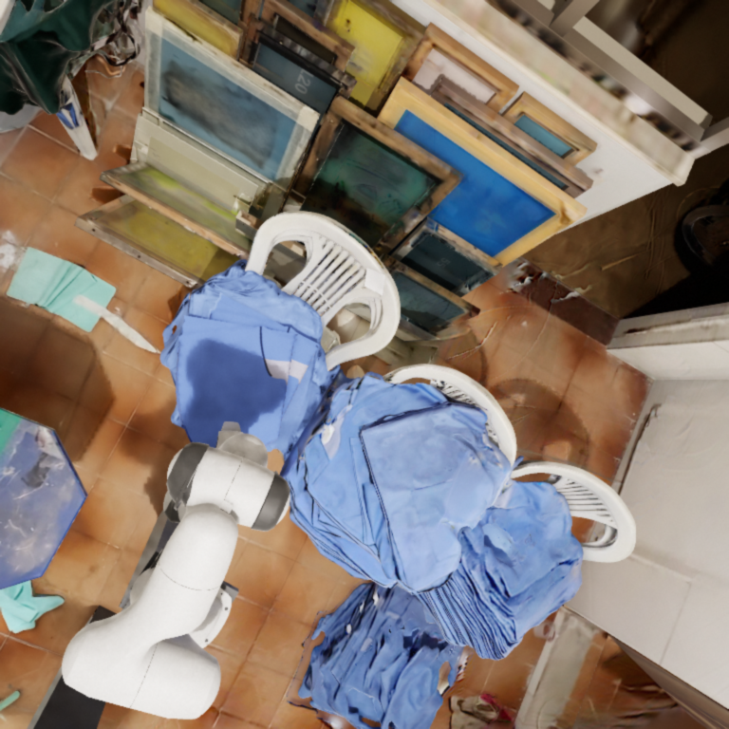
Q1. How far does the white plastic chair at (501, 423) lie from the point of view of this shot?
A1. 4.7 feet.

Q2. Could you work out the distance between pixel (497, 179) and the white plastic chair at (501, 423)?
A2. 2.1 feet.

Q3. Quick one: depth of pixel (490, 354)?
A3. 7.9 feet.

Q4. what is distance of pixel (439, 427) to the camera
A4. 4.7 feet.

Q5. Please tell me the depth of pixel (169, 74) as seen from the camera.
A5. 5.0 feet.

